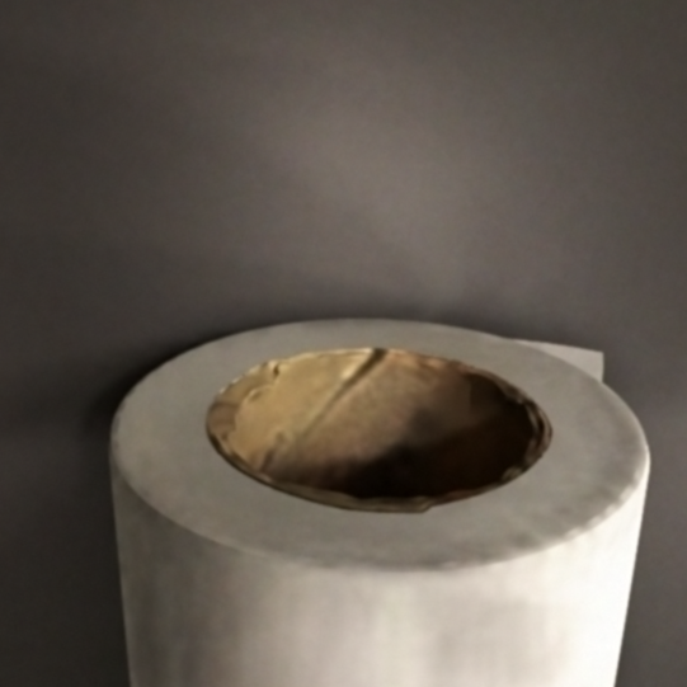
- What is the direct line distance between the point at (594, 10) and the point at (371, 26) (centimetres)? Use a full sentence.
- The actual distance between the point at (594, 10) and the point at (371, 26) is close to 2.9 centimeters.
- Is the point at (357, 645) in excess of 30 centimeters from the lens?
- nope
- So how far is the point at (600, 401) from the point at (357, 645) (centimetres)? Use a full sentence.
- The distance of the point at (600, 401) from the point at (357, 645) is about 5.0 centimeters.
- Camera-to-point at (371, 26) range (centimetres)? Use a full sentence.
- Measured from the camera, the point at (371, 26) is 16.3 centimeters away.
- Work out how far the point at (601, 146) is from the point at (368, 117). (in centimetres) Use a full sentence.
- As the crow flies, the point at (601, 146) to the point at (368, 117) is 3.2 centimeters.
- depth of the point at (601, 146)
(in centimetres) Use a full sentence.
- The point at (601, 146) lies at roughly 17.2 centimeters from the camera.
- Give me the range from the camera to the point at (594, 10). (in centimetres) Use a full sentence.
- The distance from the camera to the point at (594, 10) is 16.4 centimeters.
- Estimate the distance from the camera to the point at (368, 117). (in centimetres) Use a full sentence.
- The distance from the camera to the point at (368, 117) is 16.8 centimeters.
